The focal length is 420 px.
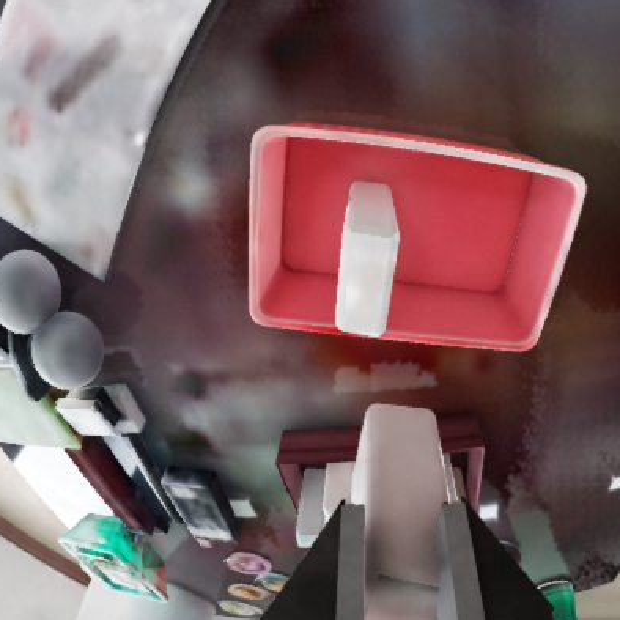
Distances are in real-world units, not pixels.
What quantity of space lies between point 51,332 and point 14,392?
9.9 cm

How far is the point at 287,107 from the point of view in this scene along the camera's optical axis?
0.204m

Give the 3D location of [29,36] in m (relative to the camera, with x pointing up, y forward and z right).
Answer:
(0.167, 0.188, -0.186)

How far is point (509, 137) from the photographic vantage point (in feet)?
0.637

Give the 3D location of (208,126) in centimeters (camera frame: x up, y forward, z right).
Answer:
(10.0, 21.4, -5.8)

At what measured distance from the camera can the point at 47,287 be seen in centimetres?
24.2

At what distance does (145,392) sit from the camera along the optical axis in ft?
1.061

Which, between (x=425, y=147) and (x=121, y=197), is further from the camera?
(x=121, y=197)

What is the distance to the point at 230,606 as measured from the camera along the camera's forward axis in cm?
56.3

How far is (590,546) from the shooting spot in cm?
40.0

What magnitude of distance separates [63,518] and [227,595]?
27.0 centimetres

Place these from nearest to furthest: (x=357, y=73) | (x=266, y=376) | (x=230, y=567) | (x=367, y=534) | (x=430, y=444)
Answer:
1. (x=367, y=534)
2. (x=430, y=444)
3. (x=357, y=73)
4. (x=266, y=376)
5. (x=230, y=567)

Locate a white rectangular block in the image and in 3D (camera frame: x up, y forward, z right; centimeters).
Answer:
(370, 299), at (0.4, 16.6, 2.4)

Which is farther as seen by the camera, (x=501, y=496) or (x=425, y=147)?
(x=501, y=496)

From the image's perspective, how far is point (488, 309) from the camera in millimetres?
224

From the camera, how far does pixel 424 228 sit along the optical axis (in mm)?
225

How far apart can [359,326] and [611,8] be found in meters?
0.222

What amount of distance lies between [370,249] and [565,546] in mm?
495
